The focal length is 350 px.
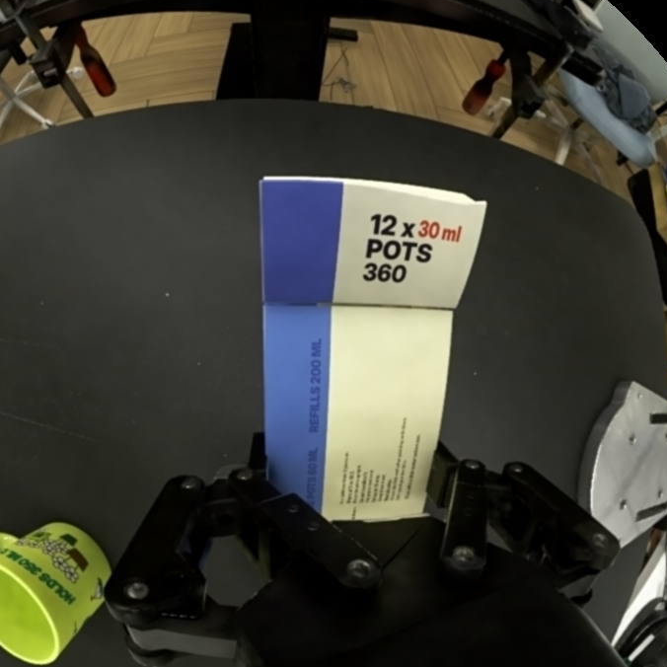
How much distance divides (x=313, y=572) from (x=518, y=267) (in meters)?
0.32

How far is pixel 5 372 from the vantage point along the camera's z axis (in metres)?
0.21

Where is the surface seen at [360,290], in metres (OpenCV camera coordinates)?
(0.009, -0.015, 0.120)

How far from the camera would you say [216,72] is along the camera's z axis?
3.858 feet

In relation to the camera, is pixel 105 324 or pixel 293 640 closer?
pixel 293 640

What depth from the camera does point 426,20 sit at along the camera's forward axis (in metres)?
0.28

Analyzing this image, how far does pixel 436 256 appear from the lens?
11.4 cm

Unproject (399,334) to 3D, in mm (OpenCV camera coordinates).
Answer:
(24, 0, 130)

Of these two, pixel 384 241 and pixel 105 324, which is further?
pixel 105 324

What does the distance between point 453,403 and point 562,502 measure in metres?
0.17

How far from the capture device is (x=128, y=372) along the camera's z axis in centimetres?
23.0

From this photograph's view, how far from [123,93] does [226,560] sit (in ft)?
5.66

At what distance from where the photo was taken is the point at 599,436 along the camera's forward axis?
27.3 centimetres

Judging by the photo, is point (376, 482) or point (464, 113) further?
point (464, 113)

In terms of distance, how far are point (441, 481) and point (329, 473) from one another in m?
0.05

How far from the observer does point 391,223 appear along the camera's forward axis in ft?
0.35

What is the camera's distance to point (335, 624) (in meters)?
0.05
